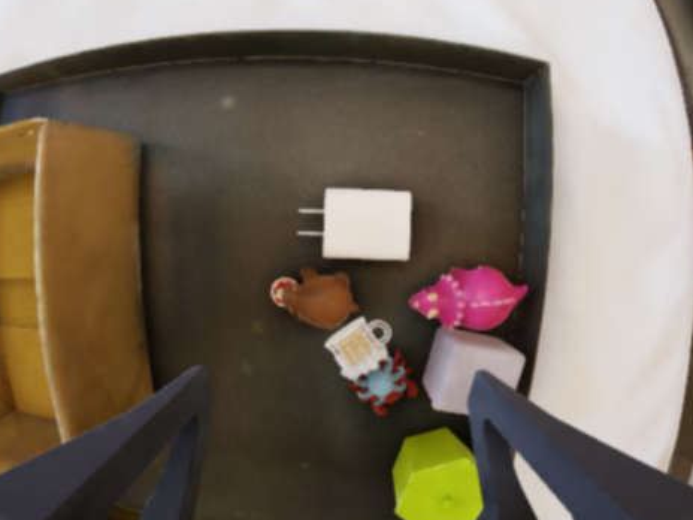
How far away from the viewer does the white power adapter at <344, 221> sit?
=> It's 7.7 in away.
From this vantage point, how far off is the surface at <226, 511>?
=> Roughly 8.8 in.
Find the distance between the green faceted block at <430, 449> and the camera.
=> Its depth is about 7.8 in.
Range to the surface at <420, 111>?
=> Somewhere near 8.2 in.
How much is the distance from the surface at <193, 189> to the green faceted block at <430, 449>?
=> Estimated: 8.0 in.
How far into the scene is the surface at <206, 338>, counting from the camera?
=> Close to 8.5 in.
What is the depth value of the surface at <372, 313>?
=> 8.5 in or so.
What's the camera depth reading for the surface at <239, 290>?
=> It's 8.5 in away.
